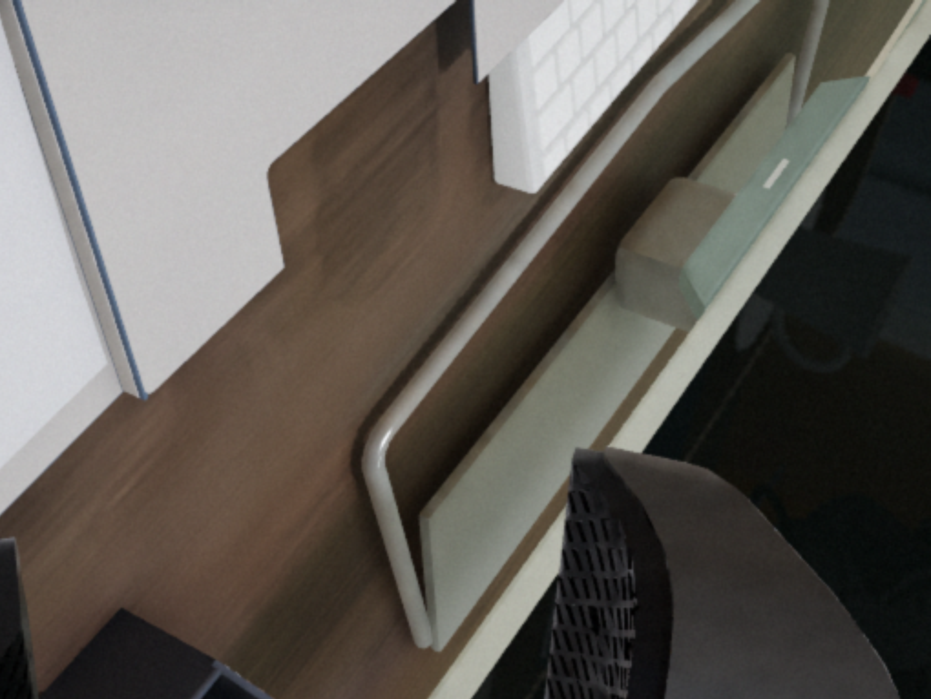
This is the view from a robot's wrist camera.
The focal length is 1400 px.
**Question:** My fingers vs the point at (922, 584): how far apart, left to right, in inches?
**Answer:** 8.2 inches right

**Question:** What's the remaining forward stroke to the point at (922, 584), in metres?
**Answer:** 0.260 metres

